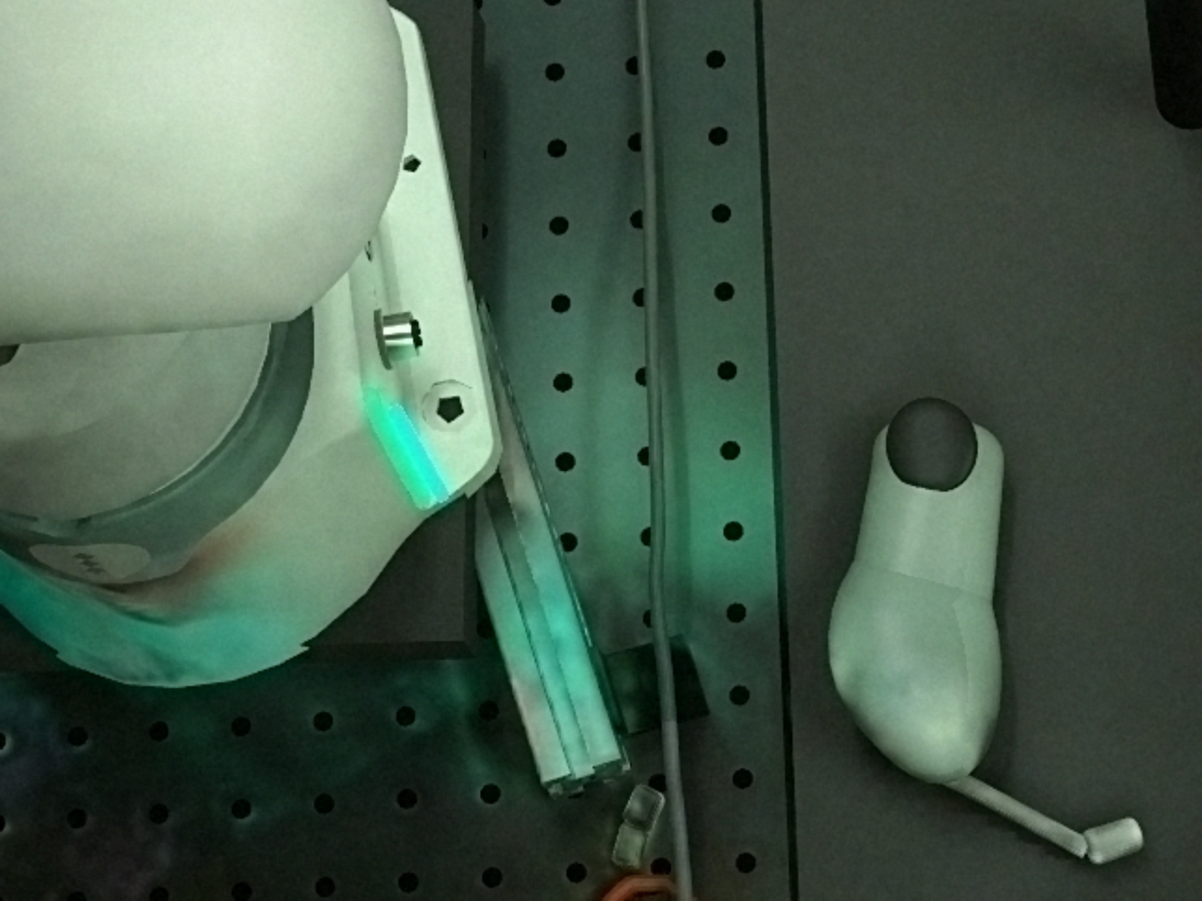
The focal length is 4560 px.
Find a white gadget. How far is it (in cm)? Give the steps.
Position in the image: (918, 591)
Edge pixels: (914, 775), (917, 398)
Size in pixels = √((917 - 914)² + (775 - 398)²) = 377 px
Actual size ≈ 11.4 cm
Distance = focal length × actual size / size in pixels = 4560 × 11.4 / 377 = 137.9 cm
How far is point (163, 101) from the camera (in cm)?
97.5
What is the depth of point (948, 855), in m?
1.356
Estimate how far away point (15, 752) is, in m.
1.391
